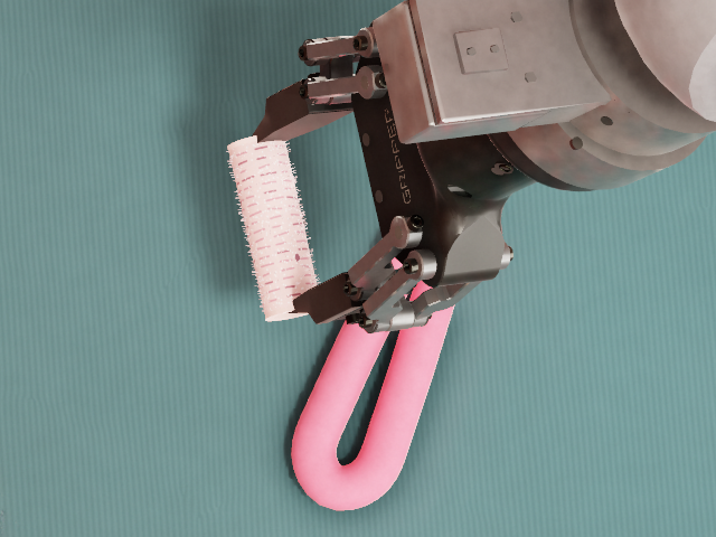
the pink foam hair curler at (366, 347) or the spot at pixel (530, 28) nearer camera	The spot at pixel (530, 28)
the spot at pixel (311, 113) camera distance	1.21m
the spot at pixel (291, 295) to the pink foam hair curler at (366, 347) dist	0.07m
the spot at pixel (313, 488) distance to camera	1.29m
